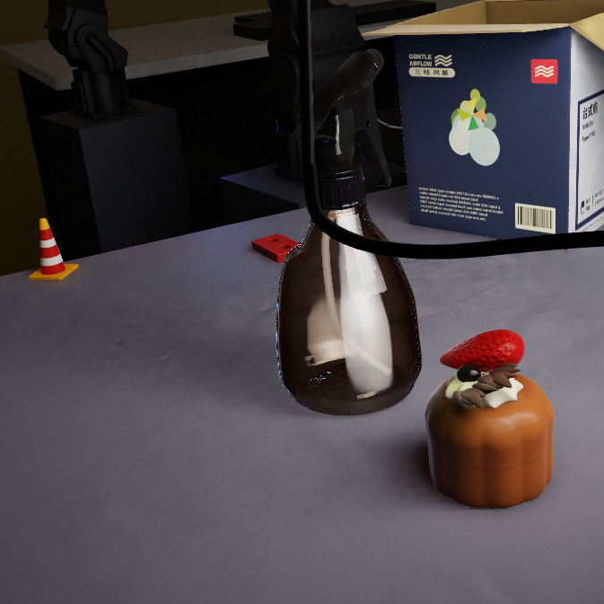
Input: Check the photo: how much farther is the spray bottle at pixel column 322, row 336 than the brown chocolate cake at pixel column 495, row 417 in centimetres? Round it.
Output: Relative to the camera, the spray bottle at pixel column 322, row 336 is deeper than the brown chocolate cake at pixel column 495, row 417 by 8 cm.
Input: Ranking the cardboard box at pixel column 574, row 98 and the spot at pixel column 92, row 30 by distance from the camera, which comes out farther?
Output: Of the cardboard box at pixel column 574, row 98 and the spot at pixel column 92, row 30, the one with the larger depth is the spot at pixel column 92, row 30.
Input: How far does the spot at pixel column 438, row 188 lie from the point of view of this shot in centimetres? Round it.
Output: By my estimate, the spot at pixel column 438, row 188 is 75 cm from the camera.
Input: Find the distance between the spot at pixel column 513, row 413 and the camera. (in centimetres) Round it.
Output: In this image, the depth of the spot at pixel column 513, row 413 is roughly 41 cm.
